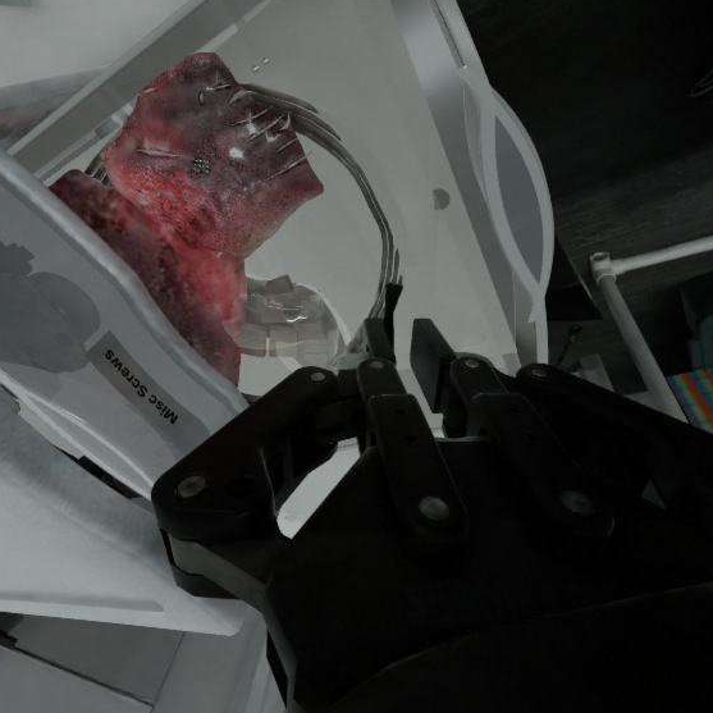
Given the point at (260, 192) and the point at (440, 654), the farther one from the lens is the point at (260, 192).
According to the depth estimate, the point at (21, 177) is 11 cm from the camera.
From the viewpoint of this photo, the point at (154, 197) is 13 cm away.
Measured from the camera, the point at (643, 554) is 7 cm away.
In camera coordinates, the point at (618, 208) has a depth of 98 cm.
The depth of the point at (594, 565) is 7 cm.
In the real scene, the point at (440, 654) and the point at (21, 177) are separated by 14 cm, point to point.
